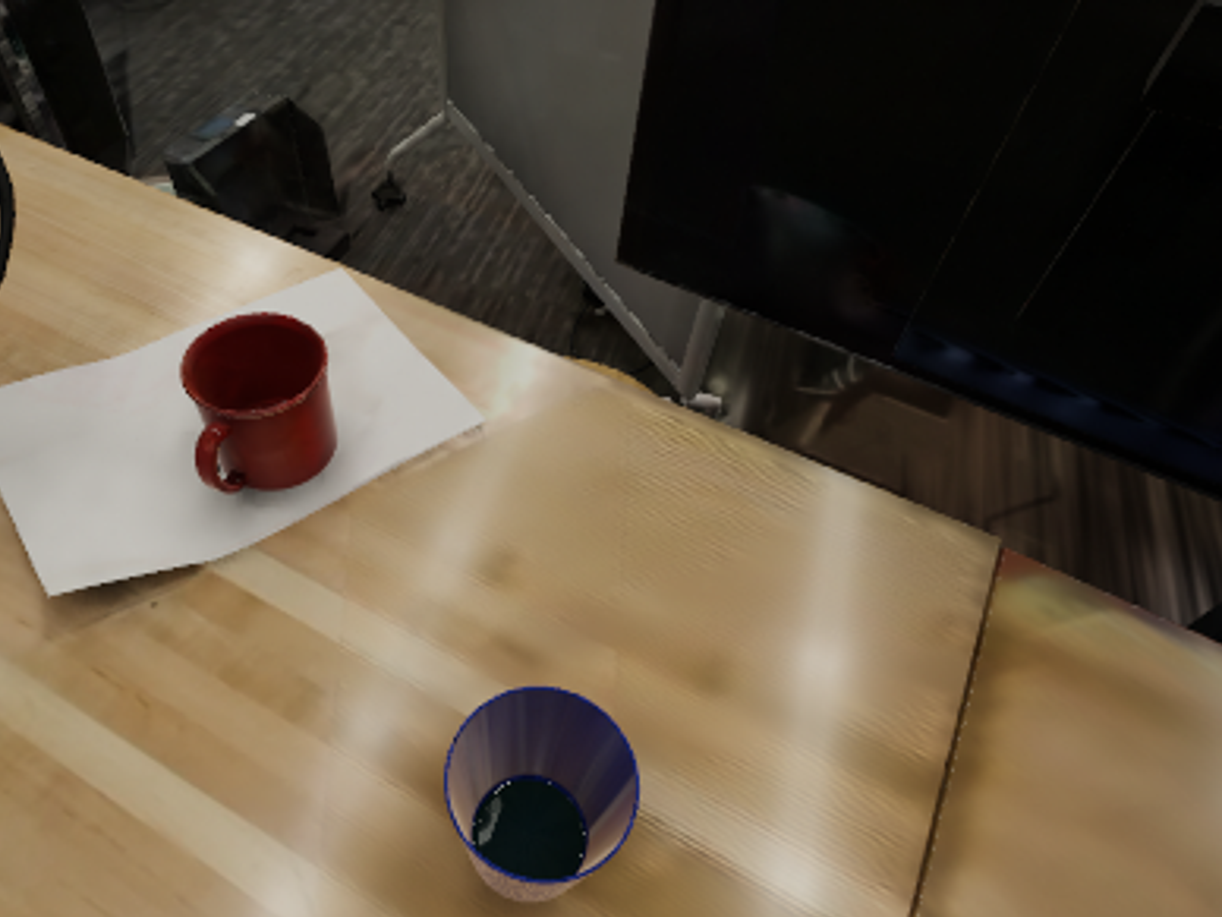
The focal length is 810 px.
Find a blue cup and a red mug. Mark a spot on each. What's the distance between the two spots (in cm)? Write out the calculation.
Blue cup: at (581, 783), depth ≈ 40.7 cm
Red mug: at (259, 395), depth ≈ 56.9 cm
Difference across the image ≈ 30.0 cm
Depth difference = 56.9 − 40.7 = 16.2 cm
Straight-line distance = √(difference across the image² + depth difference²) = √(30.0² + 16.2²) = 34.1 cm
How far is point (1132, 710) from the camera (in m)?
0.47
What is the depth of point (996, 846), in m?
0.42
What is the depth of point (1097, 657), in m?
0.48
